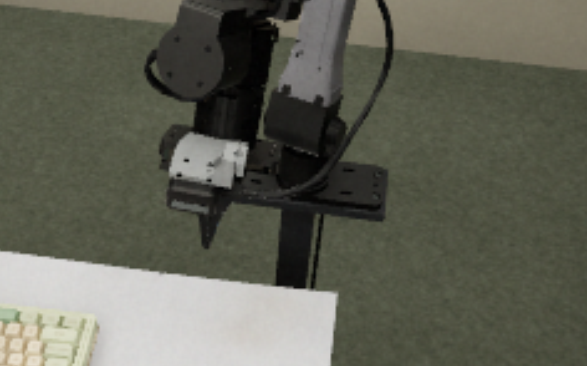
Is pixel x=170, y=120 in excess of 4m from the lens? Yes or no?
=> no
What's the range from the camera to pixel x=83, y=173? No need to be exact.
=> Its depth is about 2.2m.
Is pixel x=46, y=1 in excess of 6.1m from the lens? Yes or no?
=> no
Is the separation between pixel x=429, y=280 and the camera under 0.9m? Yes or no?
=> no
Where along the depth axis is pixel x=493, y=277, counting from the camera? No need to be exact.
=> I'd say 2.0m.
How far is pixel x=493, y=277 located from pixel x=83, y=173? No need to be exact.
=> Looks like 0.9m.
